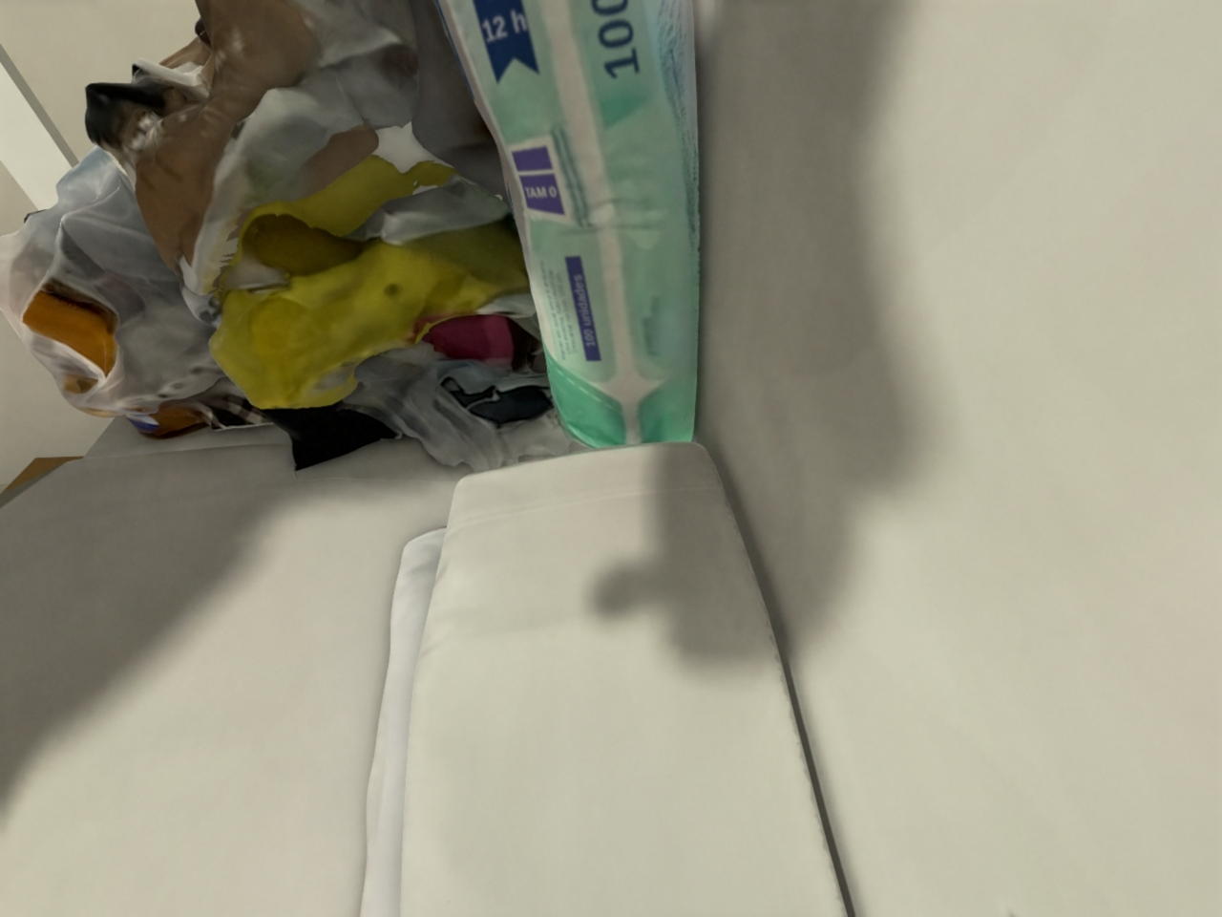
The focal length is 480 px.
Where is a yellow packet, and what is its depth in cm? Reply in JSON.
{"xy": [278, 302], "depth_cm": 30.8}
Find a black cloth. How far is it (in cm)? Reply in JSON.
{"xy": [312, 428], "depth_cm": 37.7}
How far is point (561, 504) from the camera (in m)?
0.278
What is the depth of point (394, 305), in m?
0.346
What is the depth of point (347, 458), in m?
0.406
